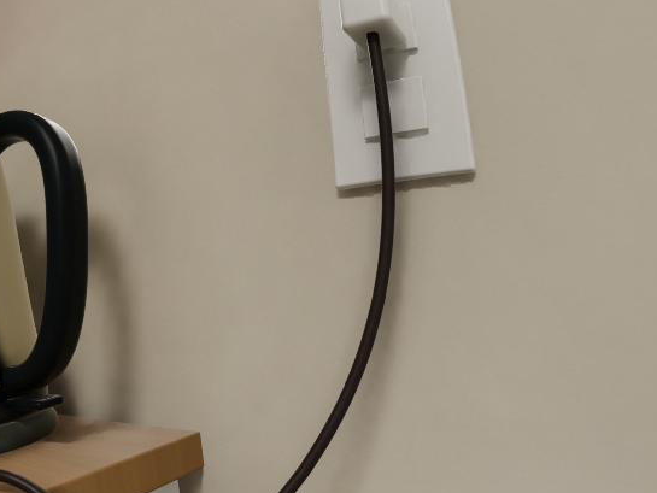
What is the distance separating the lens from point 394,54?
0.247 metres

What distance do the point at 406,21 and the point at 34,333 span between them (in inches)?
11.71

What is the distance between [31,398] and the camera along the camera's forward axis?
0.253m

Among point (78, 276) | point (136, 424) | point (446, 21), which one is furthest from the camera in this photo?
point (136, 424)

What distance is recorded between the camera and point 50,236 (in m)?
0.251

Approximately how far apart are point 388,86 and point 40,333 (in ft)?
0.733

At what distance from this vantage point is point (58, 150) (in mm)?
258

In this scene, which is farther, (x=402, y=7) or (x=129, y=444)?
(x=129, y=444)

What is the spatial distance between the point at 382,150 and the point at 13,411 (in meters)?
0.255

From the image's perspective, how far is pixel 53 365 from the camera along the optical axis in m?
0.252

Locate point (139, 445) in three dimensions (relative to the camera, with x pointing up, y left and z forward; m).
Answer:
(-0.111, 0.108, 0.263)

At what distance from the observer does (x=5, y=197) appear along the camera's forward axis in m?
0.300

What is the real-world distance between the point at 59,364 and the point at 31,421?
0.176 feet

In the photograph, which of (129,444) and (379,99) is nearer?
(379,99)

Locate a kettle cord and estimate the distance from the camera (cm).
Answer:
[341, 412], 21.4 cm

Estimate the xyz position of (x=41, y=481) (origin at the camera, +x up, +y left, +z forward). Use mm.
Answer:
(-106, 136, 198)

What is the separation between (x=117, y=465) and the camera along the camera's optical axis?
0.229 metres

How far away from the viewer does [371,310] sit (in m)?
0.222
